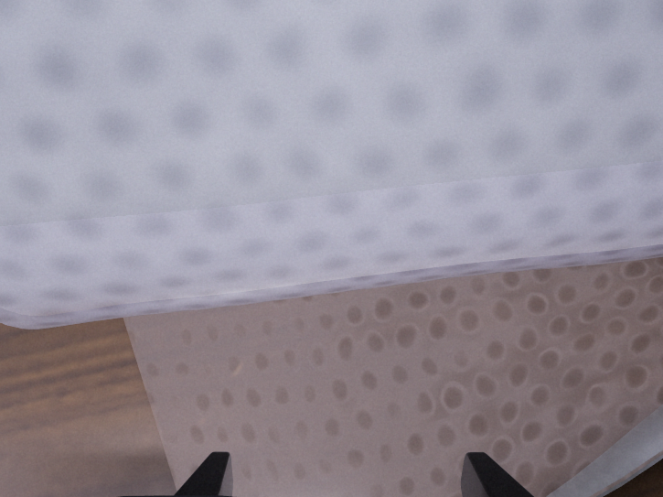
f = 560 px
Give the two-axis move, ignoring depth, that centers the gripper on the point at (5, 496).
Adjust 10.0 cm to the left and 3.7 cm down.
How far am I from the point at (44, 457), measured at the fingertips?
10.0 cm away.
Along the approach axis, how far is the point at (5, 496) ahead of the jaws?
2.9 cm more.
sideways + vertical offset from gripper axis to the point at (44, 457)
Aligning the claw with the point at (44, 457) in gripper coordinates takes 9.0 cm to the left and 2.8 cm down.
